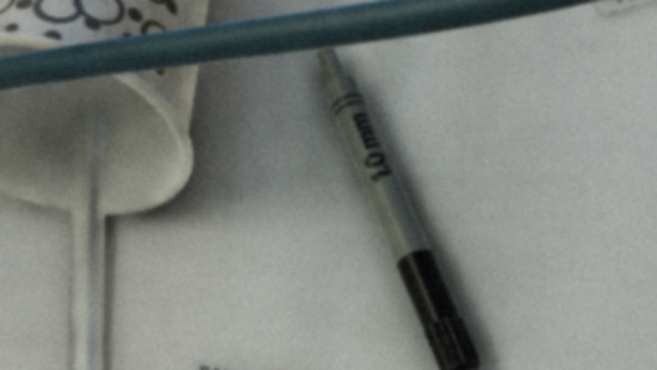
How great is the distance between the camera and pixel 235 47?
0.244 m

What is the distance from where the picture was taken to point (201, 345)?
0.362 metres

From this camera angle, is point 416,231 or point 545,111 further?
point 545,111

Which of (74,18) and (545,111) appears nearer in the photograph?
(74,18)

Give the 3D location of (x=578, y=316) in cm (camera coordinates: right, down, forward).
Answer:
(7.8, 4.1, 35.7)

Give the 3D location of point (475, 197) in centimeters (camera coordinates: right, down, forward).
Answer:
(4.9, 0.4, 38.0)

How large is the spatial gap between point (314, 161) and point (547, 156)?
0.079 m

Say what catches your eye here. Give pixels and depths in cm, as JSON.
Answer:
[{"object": "teal cable", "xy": [204, 42], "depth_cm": 24.7}, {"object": "marker", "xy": [365, 141], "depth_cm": 38.0}]

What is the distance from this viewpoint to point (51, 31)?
32.2 cm

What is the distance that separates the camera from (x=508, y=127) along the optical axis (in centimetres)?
39.2

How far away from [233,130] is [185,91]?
0.166ft

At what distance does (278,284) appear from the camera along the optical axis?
0.370 m

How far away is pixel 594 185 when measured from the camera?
14.93 inches

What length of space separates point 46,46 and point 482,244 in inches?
5.96

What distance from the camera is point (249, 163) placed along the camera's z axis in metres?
0.393

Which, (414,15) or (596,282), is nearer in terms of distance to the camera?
(414,15)

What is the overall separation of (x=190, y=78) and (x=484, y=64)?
109 millimetres

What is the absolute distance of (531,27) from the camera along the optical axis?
1.349ft
